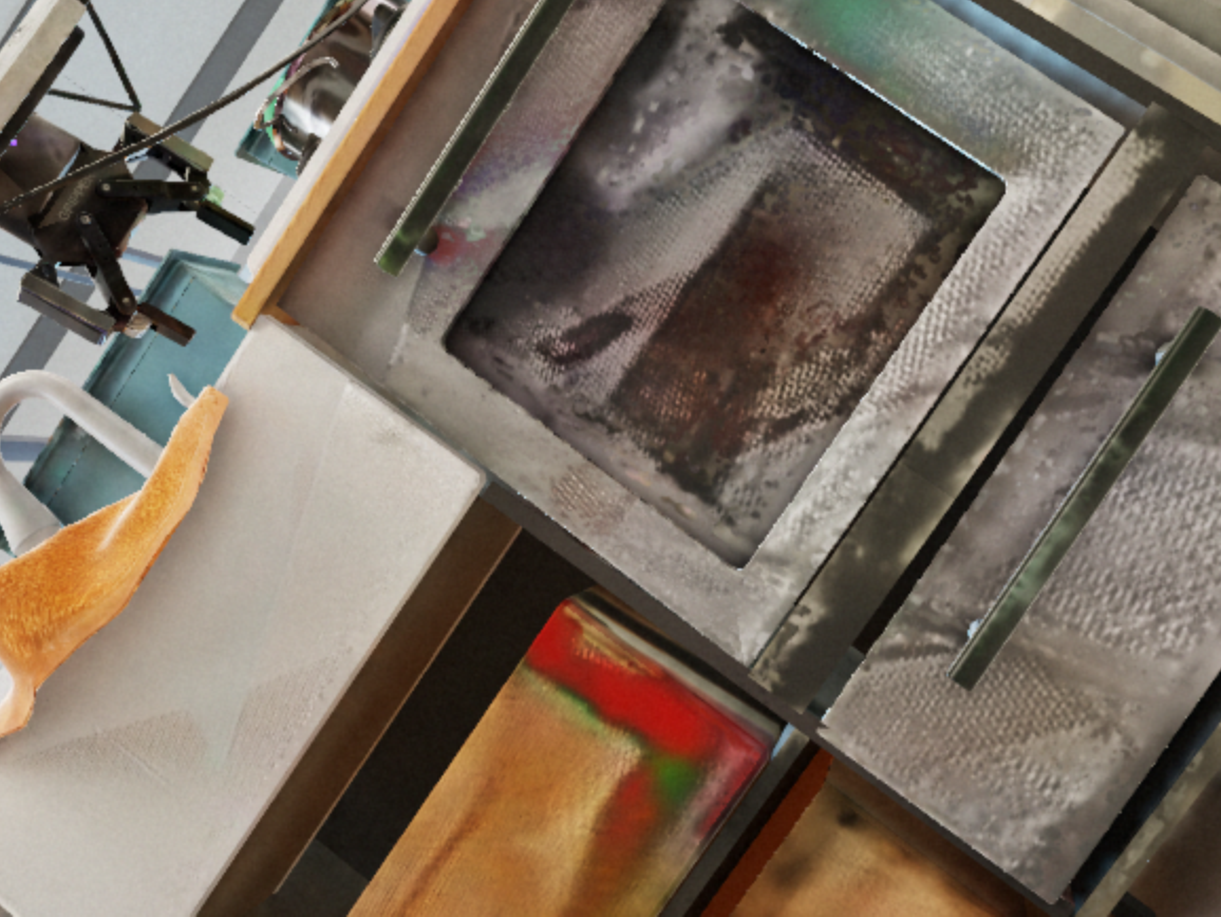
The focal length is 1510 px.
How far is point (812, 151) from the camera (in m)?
0.747
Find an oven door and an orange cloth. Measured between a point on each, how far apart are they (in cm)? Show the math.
Oven door: pixel (611, 267), depth ≈ 76.8 cm
Orange cloth: pixel (81, 590), depth ≈ 77.4 cm
Gap across the image ≈ 31.9 cm
Depth gap = 77.4 - 76.8 = 0.6 cm
Straight-line distance = √(gap across the image² + depth gap²) = √(31.9² + 0.6²) = 31.9 cm
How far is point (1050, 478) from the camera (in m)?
0.718
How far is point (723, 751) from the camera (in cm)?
74.1
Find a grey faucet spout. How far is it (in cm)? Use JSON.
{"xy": [34, 520], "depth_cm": 104.5}
